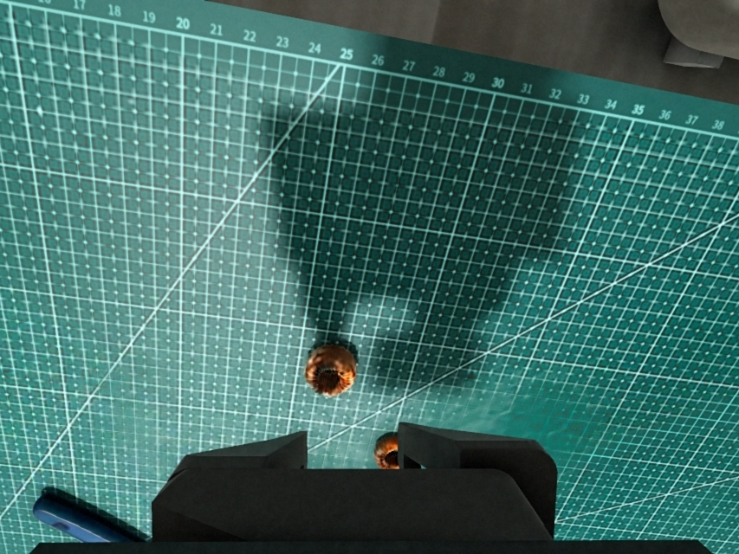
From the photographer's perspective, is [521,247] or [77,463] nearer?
[521,247]

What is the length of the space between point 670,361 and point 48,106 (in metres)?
0.26

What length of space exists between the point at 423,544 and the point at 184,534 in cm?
4.3

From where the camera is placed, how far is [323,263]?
175mm

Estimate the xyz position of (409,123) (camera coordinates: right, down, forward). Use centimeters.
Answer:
(1.3, -5.1, 15.4)

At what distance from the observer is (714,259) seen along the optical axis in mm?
188

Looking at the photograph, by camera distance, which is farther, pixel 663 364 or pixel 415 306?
pixel 663 364

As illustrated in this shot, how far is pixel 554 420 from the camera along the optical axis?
0.22 meters

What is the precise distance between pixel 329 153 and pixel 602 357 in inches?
5.75

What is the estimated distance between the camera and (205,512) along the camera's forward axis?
81mm

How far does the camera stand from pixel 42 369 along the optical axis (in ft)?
0.61

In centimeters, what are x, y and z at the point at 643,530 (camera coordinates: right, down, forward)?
(14.7, 13.7, 25.7)

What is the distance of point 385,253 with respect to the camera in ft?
0.57

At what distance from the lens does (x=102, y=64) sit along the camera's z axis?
13.7 cm

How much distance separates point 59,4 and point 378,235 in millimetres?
122

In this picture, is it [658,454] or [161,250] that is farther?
[658,454]

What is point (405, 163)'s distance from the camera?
16.0 cm
